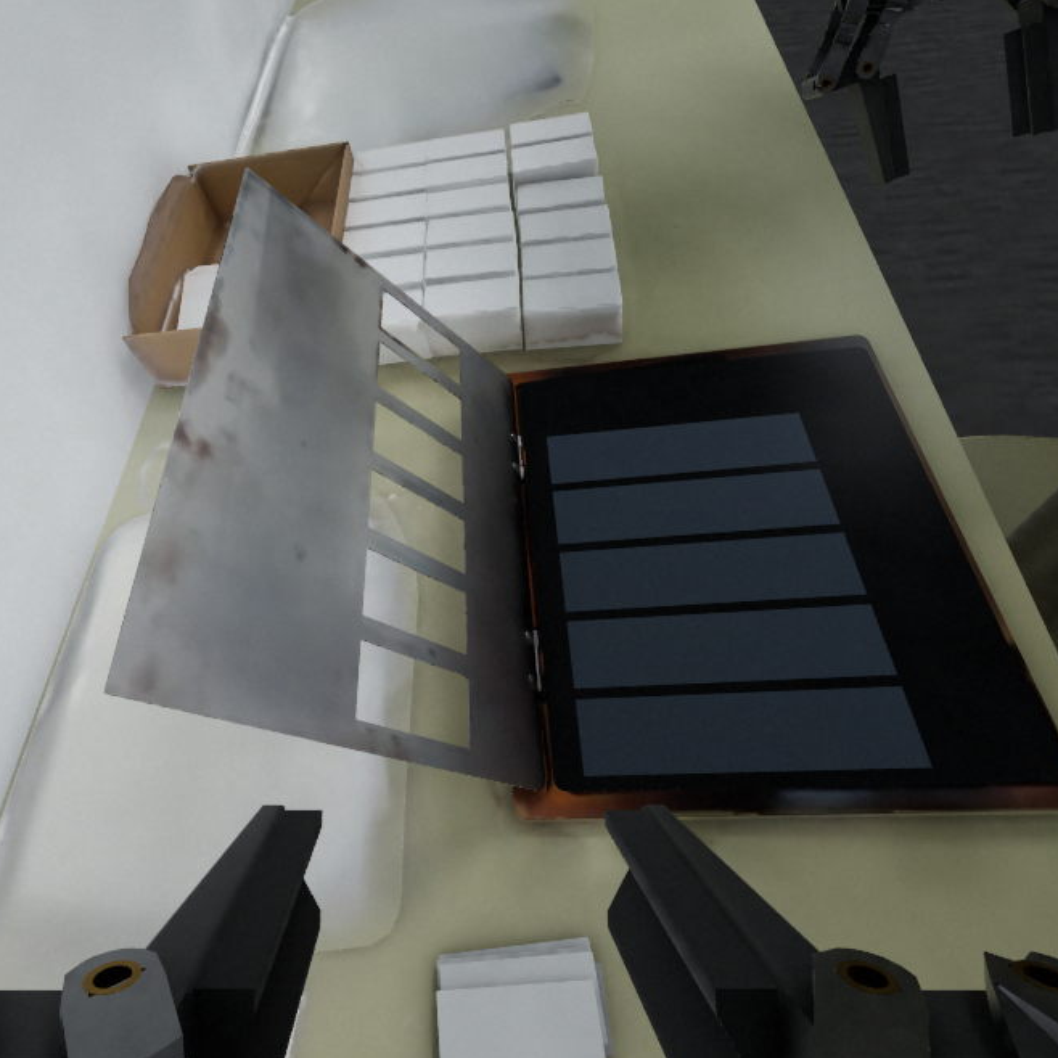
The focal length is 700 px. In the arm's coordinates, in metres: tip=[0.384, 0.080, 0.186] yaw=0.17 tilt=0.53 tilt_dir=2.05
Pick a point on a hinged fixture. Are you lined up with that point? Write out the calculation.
Hinged fixture: pixel (277, 553)
Spot straight below the gripper: (534, 906)
Error right in the picture ~ -0.089 m
Error up in the picture ~ 0.121 m
Picture right, in the arm's axes = (cos(yaw), sin(yaw)) = (cos(0.17), sin(0.17)) = (0.986, 0.169)
Picture up, in the arm's axes = (-sin(yaw), cos(yaw)) = (-0.169, 0.986)
Move = error right * picture right + error up * picture up = -0.089 * (0.986, 0.169) + 0.121 * (-0.169, 0.986) = (-0.108, 0.104) m
New position = tip + move = (0.384, 0.080) + (-0.108, 0.104) = (0.276, 0.184) m
Distance to move = sqrt((-0.108)**2 + 0.104**2) = 0.150 m
Lined up (within 0.02 m)? 0.150 >= 0.02, so no
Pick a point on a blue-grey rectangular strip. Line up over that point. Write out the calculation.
Blue-grey rectangular strip: pixel (751, 581)
Spot straight below the gripper: (534, 906)
Error right in the picture ~ 0.144 m
Error up in the picture ~ 0.161 m
Picture right, in the arm's axes = (cos(yaw), sin(yaw)) = (cos(0.17), sin(0.17)) = (0.986, 0.169)
Picture up, in the arm's axes = (-sin(yaw), cos(yaw)) = (-0.169, 0.986)
Move = error right * picture right + error up * picture up = 0.144 * (0.986, 0.169) + 0.161 * (-0.169, 0.986) = (0.115, 0.183) m
New position = tip + move = (0.384, 0.080) + (0.115, 0.183) = (0.499, 0.263) m
Distance to move = sqrt(0.115**2 + 0.183**2) = 0.216 m
Lined up already (within 0.02 m)? 0.216 >= 0.02, so no
